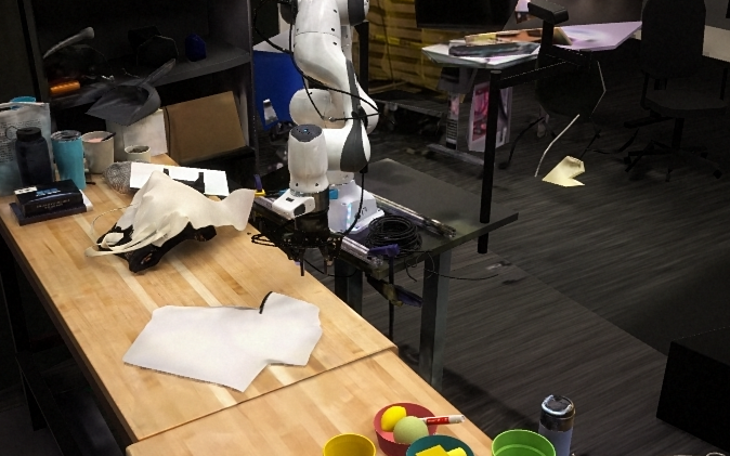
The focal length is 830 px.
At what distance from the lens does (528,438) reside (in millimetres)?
1197

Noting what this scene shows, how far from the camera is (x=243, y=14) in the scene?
11.047 ft

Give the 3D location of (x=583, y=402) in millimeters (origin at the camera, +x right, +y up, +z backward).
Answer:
(872, -697, -3285)

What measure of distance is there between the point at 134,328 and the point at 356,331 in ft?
1.668

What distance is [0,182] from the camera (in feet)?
8.344

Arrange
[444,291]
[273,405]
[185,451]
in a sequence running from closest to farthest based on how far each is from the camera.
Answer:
[185,451] < [273,405] < [444,291]

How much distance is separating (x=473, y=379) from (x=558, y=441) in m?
1.700

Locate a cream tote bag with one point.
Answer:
(158, 217)

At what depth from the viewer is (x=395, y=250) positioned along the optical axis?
83.51 inches

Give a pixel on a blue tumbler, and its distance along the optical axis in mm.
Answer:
[69,166], 2553 mm

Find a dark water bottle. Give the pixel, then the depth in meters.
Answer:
(34, 166), 2.490 meters

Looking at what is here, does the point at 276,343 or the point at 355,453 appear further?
the point at 276,343

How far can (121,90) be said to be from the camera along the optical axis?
2884mm

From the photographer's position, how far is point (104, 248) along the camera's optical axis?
2.240 meters

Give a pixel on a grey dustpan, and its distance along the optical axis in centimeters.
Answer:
(143, 98), 291.4 centimeters

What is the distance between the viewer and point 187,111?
3415 mm

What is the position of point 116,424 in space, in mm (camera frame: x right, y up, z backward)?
(-520, -410, -1745)

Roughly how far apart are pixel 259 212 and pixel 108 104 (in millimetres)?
767

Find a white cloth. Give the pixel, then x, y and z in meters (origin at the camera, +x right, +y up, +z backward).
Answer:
(164, 347), at (-0.441, -0.262, -1.830)

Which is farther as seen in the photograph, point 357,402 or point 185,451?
point 357,402

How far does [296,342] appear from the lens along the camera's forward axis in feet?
6.057

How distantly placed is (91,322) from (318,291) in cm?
53.8
